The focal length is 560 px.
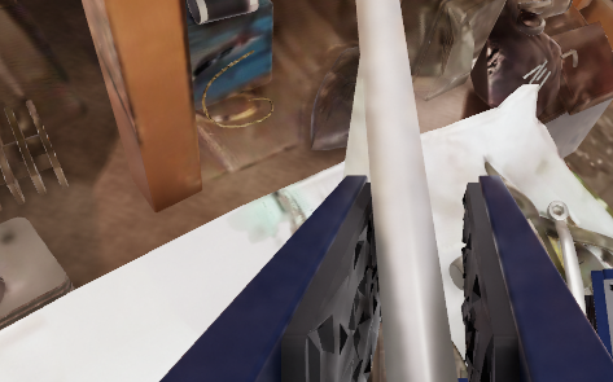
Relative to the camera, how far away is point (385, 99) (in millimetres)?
81

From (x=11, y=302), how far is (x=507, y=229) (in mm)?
563

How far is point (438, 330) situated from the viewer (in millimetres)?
64

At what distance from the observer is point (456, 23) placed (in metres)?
0.601

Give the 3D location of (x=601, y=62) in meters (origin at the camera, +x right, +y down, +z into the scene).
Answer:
(0.459, -0.198, 0.773)

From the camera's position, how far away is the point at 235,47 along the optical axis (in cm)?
65.9

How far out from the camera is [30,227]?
0.594m

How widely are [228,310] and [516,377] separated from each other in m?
0.025

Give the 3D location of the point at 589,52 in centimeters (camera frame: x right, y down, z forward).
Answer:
(44.3, -21.7, 78.2)

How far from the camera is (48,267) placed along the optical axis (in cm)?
57.5

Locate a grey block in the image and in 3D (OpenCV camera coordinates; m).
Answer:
[464, 21], at (0.181, -0.196, 0.597)

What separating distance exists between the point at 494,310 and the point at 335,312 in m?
0.016

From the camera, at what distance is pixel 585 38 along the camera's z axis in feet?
2.621

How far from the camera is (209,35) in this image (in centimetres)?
62.4
